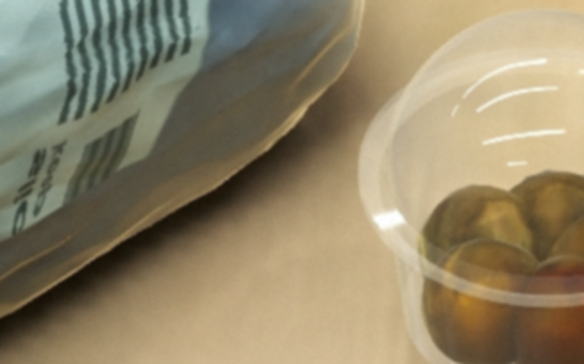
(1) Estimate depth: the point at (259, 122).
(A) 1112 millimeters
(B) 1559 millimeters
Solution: (A) 1112 millimeters
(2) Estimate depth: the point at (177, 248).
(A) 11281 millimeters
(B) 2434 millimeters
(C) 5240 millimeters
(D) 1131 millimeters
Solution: (D) 1131 millimeters
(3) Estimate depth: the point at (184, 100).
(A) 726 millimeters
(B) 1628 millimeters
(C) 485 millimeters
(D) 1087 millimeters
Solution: (D) 1087 millimeters
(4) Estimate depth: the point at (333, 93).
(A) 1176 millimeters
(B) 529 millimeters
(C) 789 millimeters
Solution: (A) 1176 millimeters
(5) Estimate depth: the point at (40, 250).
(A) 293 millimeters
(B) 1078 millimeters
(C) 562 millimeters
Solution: (B) 1078 millimeters
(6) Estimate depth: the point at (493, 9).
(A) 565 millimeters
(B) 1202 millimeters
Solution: (B) 1202 millimeters
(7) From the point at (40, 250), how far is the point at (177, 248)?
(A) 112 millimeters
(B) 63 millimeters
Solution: (B) 63 millimeters
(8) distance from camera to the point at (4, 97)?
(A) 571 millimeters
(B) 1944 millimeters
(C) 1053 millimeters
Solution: (C) 1053 millimeters
